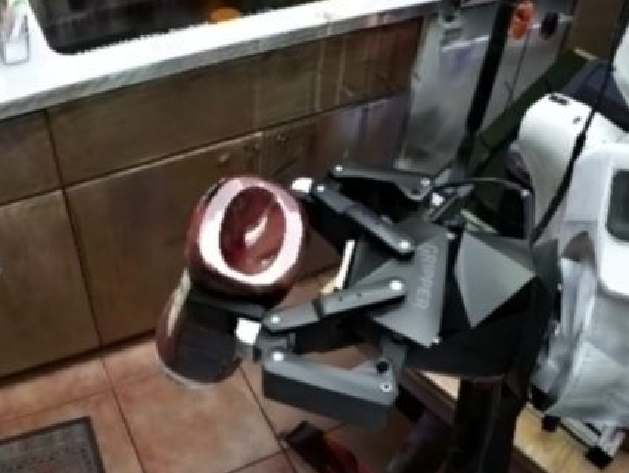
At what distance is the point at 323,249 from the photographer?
1.85 m

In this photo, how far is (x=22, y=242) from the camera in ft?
4.06

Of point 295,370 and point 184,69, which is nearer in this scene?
point 295,370

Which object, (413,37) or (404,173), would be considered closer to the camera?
(404,173)

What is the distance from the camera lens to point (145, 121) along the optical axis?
1201 millimetres

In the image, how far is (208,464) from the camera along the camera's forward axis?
4.999 feet

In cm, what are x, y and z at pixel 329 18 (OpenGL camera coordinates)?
(4.2, 45.4, -127.1)

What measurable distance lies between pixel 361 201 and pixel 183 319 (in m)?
0.12

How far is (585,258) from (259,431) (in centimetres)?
144.5

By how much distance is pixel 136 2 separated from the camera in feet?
4.99

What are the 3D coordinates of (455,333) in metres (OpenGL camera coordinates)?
(0.063, -0.042, -0.270)

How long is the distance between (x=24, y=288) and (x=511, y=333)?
1304 mm

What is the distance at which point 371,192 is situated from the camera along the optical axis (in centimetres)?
34.4

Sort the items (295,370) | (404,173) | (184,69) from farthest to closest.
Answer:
(184,69) > (404,173) > (295,370)

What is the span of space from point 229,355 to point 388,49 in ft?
4.01

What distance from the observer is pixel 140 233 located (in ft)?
4.62

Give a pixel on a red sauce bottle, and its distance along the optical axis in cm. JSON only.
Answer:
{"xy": [257, 223], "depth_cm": 31.1}

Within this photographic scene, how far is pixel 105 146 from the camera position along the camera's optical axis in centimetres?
119.0
